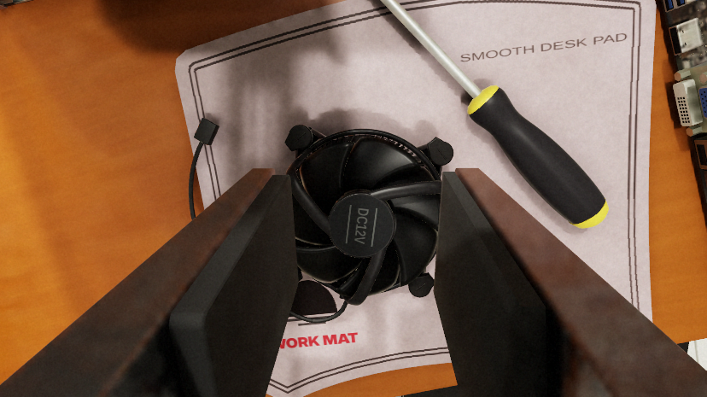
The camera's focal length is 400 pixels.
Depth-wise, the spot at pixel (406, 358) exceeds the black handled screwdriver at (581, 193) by 5 cm.
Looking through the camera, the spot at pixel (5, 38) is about 24 cm away.
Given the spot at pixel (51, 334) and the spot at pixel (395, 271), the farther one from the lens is the spot at pixel (51, 334).
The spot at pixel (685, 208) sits 24 cm from the camera.
